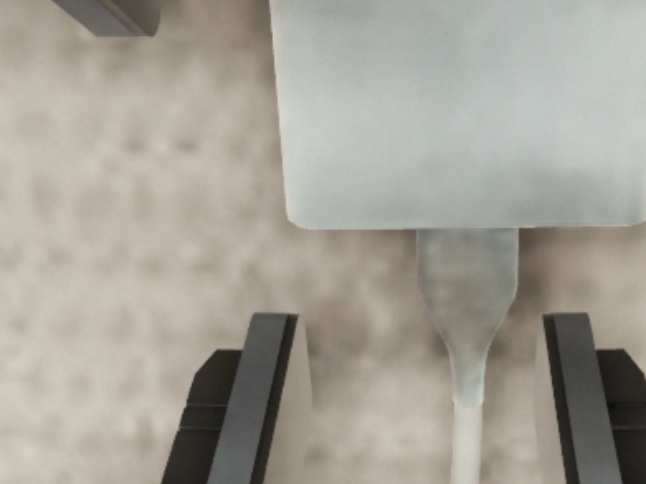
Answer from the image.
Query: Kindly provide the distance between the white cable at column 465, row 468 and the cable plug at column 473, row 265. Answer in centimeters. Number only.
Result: 3.4
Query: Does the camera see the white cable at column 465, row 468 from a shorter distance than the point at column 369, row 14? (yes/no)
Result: no
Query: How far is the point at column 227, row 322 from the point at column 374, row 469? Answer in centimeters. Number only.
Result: 3.8
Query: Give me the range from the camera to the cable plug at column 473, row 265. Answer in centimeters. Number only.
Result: 14.4
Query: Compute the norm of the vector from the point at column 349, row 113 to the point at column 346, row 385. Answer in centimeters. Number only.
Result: 6.4
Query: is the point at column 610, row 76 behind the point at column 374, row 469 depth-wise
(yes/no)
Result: no
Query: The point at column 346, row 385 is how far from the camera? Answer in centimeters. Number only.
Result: 17.6
